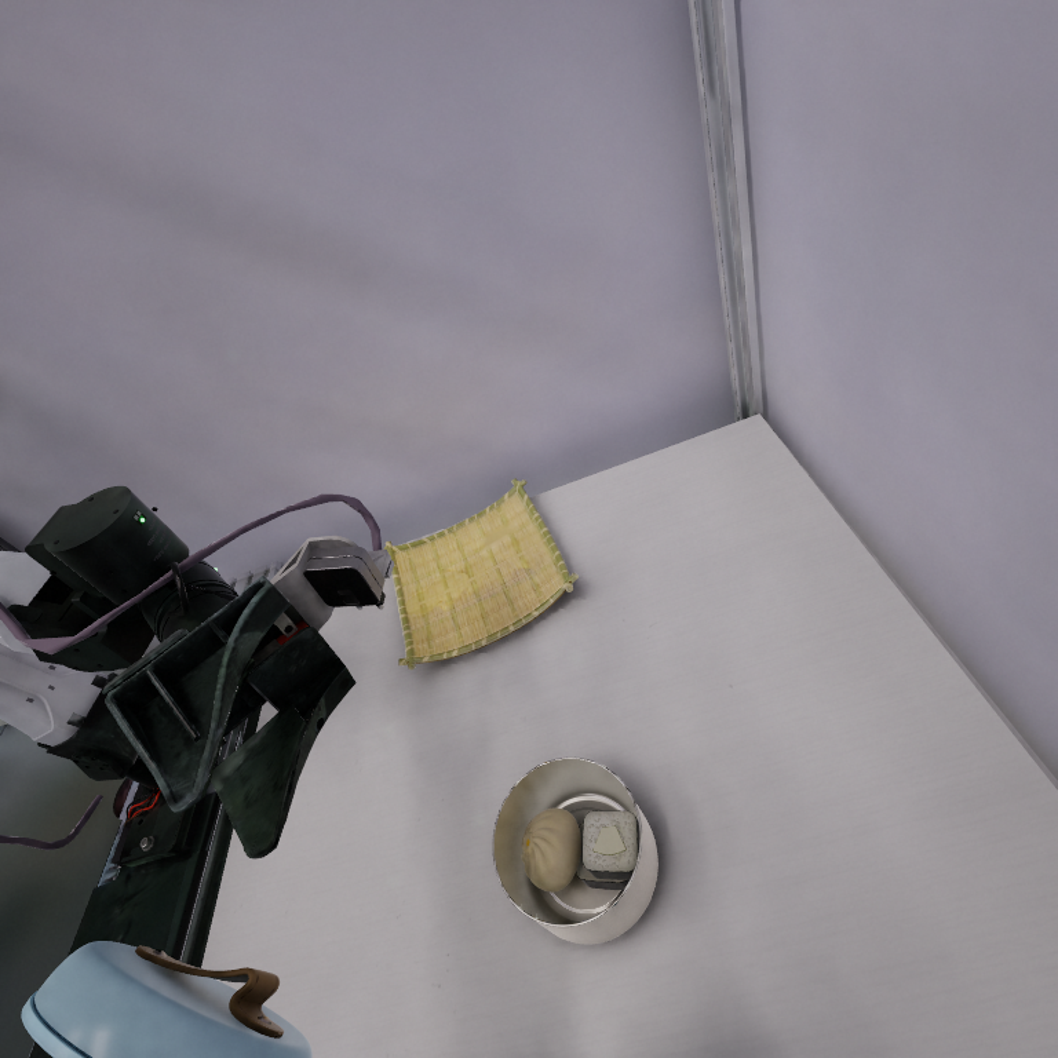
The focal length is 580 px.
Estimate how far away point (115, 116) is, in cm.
52.7
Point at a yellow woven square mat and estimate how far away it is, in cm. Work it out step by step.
Pixel: (475, 564)
Opposite edges: (399, 612), (552, 536)
Span in the image = √((552 - 399)² + (612 - 536)²) = 171 px
True span ≈ 21.1 cm
Distance = focal length × true span / span in the image = 580 × 21.1 / 171 = 71.6 cm
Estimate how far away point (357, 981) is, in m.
0.469
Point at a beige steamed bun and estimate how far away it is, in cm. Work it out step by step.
Pixel: (546, 843)
Opposite edges: (522, 850), (581, 850)
Span in the image = 581 - 522 = 59 px
True span ≈ 4.6 cm
Distance = focal length × true span / span in the image = 580 × 4.6 / 59 = 45.2 cm
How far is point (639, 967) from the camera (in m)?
0.415
